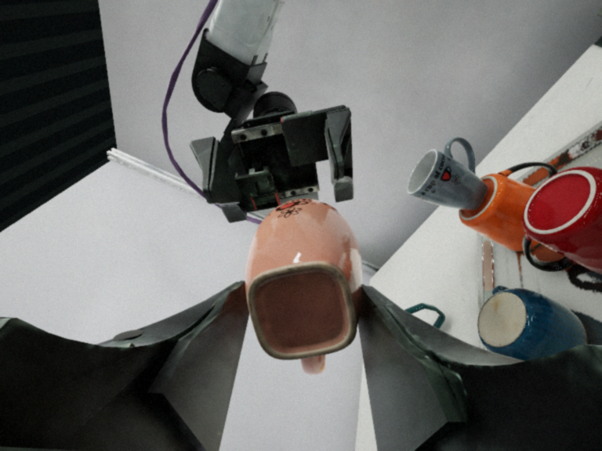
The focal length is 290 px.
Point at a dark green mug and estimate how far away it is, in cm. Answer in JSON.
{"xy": [420, 305], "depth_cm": 48.7}
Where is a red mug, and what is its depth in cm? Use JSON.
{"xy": [571, 235], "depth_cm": 26.3}
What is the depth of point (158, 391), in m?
0.064
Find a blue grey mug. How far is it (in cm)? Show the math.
Position in the image: (462, 193)
Endpoints: (439, 205), (465, 140)
Span in the image = sqrt((465 - 439)^2 + (205 - 140)^2) = 70 px
Actual span: about 9.8 cm
Depth = focal length * actual span / span in the image = 290 * 9.8 / 70 = 40.6 cm
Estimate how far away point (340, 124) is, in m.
0.235
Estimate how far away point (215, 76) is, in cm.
30.4
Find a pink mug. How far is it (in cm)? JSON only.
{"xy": [313, 264], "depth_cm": 11.0}
